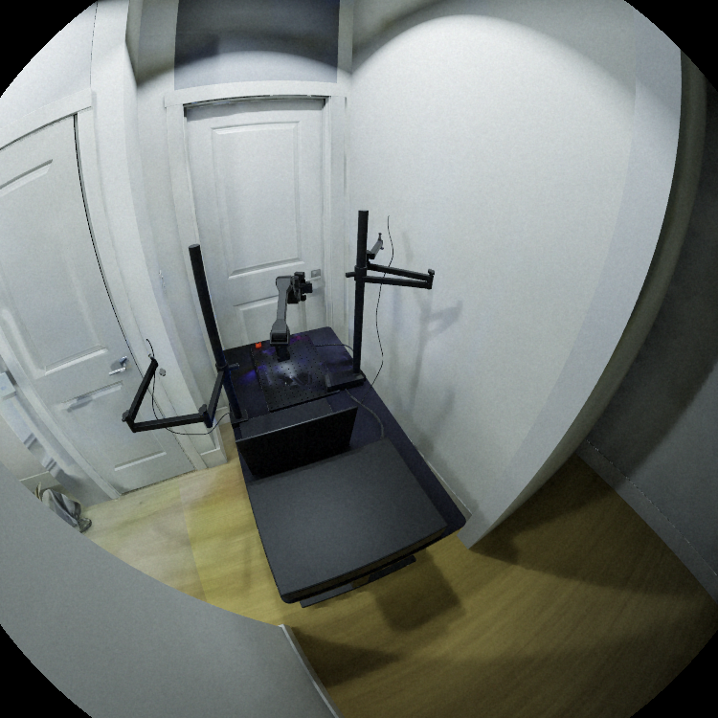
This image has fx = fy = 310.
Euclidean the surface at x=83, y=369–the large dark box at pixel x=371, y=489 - 54.4 inches
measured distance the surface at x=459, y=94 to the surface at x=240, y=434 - 58.1 inches
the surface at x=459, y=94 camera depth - 29.8 inches
